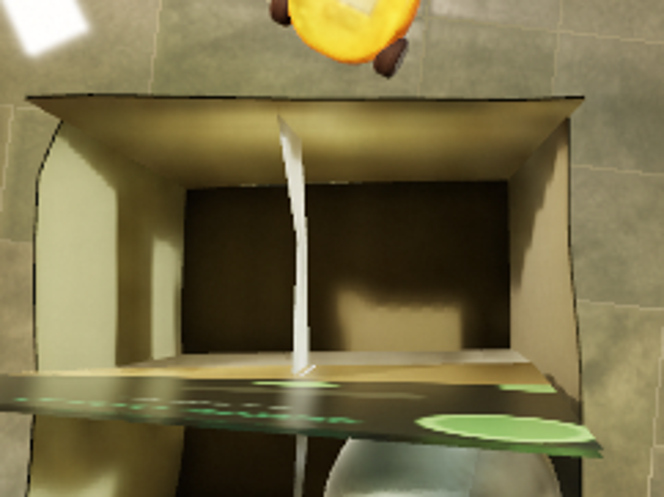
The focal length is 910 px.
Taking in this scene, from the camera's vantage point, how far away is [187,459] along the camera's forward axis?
0.290m

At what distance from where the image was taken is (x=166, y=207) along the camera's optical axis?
276 mm

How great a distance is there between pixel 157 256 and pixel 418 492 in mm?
140

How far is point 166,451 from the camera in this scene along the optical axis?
0.274m

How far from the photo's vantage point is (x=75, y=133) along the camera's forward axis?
0.210 m

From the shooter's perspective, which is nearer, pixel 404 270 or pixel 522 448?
pixel 522 448

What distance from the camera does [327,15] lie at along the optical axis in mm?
275

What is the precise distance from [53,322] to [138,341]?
0.171ft

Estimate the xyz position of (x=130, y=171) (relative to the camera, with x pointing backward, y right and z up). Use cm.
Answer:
(-24.5, -5.1, 2.0)

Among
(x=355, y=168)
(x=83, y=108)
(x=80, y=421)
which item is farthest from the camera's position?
(x=355, y=168)

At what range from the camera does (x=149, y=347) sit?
0.263 meters

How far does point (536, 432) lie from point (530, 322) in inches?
4.65

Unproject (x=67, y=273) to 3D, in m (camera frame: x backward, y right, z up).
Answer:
(-0.211, -0.058, -0.005)

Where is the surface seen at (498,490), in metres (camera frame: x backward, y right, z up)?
(-0.158, 0.029, -0.043)

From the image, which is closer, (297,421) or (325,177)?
(297,421)

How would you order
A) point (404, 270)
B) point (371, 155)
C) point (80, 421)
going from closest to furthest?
point (80, 421), point (371, 155), point (404, 270)

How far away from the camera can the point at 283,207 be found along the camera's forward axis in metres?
0.290

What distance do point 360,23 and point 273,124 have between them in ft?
0.272

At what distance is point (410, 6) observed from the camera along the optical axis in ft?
0.890

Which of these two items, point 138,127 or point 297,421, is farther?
point 138,127

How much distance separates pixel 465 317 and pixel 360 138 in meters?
0.087

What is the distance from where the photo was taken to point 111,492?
0.769ft

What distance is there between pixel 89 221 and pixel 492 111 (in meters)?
0.098
